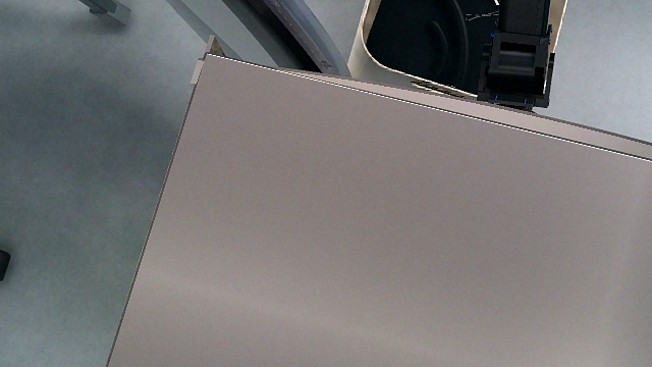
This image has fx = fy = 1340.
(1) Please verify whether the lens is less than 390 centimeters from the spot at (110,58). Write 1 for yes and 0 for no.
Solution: 1
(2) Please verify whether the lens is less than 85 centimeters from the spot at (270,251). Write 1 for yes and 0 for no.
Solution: 0
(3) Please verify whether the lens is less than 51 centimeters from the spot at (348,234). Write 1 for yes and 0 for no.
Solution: 0
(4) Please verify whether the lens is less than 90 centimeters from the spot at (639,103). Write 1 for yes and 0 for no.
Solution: 0
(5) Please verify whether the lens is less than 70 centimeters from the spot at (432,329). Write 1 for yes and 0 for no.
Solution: 0
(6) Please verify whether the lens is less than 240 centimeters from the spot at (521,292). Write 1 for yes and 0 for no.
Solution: 1
